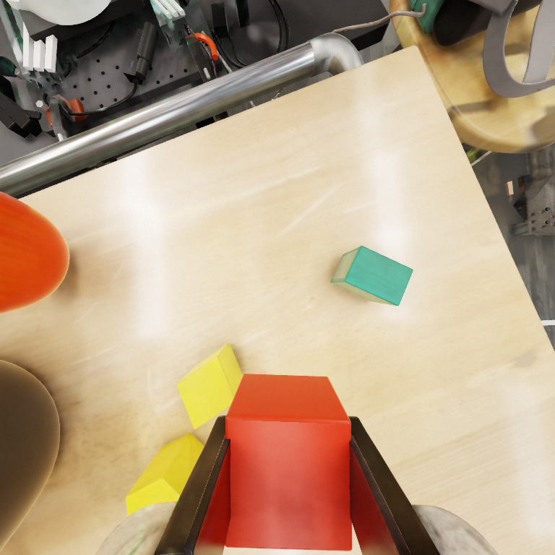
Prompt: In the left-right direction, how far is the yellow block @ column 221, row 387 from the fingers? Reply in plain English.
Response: Approximately 4.1 cm left.

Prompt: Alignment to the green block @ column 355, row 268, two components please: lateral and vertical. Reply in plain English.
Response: Move the gripper 4.9 cm right and 6.6 cm up.

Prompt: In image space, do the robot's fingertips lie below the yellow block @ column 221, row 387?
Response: Yes.

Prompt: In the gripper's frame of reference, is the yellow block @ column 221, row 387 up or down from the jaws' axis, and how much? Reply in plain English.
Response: For the arm to point straight at the yellow block @ column 221, row 387, its up/down shift in the tool frame is 1.4 cm down.

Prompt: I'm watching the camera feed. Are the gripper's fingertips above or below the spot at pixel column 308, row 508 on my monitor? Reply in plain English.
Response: In the picture, the gripper's fingertips are above the spot at pixel column 308, row 508.

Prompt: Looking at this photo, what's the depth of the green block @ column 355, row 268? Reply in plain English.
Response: 13.0 cm or so.

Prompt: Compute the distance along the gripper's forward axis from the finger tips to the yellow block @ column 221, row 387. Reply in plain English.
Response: 6.2 cm forward.

